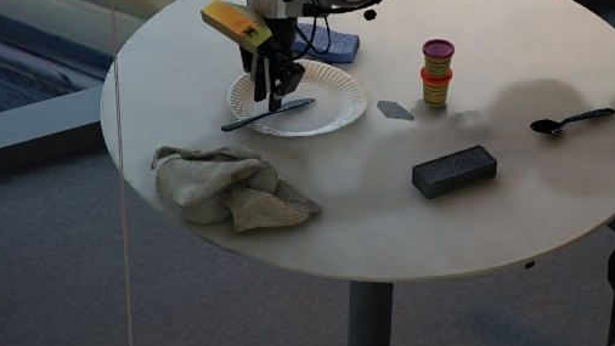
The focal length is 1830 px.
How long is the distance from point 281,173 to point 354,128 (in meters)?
0.166

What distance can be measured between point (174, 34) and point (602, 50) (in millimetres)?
727

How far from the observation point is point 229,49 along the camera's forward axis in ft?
10.227

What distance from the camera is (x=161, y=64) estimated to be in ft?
10.097

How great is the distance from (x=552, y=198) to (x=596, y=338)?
143.8cm

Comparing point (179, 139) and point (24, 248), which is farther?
point (24, 248)

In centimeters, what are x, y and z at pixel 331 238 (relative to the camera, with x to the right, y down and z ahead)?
(3.5, 9.7, 271.9)

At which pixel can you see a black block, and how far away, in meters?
(472, 162), 2.823 meters

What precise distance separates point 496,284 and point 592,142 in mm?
1431

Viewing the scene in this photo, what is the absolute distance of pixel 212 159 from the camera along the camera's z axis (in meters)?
2.783

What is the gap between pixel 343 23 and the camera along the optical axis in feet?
10.442

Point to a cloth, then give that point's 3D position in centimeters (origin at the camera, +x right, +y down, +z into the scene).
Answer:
[259,203], at (-7.1, 4.5, 271.2)

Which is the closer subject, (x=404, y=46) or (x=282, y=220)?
(x=282, y=220)

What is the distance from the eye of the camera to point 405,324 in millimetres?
4193

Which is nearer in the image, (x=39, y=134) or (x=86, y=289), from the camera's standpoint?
(x=86, y=289)

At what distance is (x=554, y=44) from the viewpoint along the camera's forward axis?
3136 millimetres

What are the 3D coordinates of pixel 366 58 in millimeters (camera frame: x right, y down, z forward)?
(99, -193, 3097)

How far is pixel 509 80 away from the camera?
120.04 inches

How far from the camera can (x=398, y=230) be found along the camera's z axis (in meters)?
2.736
